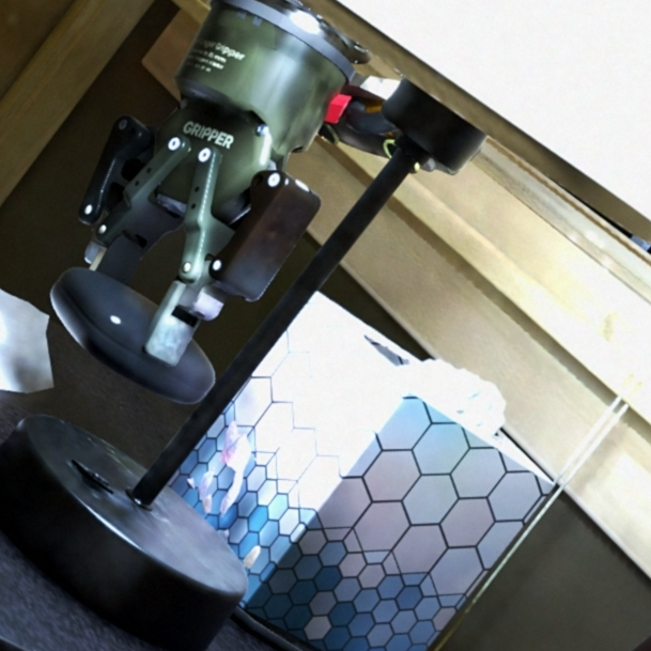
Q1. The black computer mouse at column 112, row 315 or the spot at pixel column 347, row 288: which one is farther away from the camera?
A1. the spot at pixel column 347, row 288

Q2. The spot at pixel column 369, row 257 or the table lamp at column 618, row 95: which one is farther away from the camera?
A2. the spot at pixel column 369, row 257

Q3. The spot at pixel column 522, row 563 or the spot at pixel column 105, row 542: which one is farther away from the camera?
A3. the spot at pixel column 522, row 563

